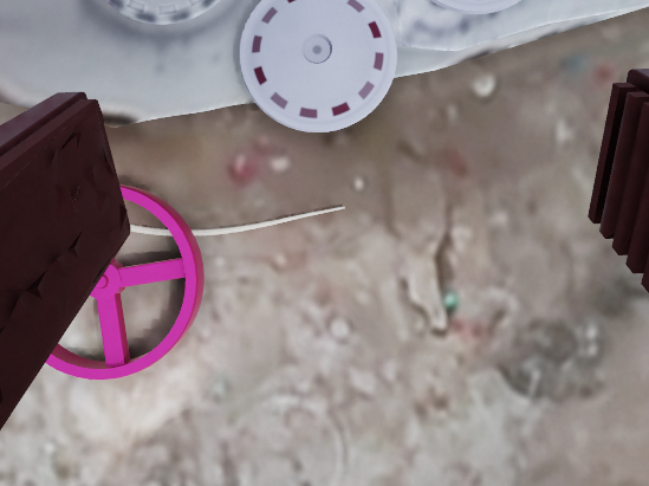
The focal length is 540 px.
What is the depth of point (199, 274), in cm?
17.9
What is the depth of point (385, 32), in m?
0.181
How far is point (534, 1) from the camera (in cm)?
18.5
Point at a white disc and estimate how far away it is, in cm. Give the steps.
Pixel: (322, 50)
Opposite edges: (238, 54), (396, 54)
Size in the image = 396 - 238 = 158 px
True size: about 5.2 cm
Depth = focal length * true size / size in the image = 540 * 5.2 / 158 = 17.8 cm
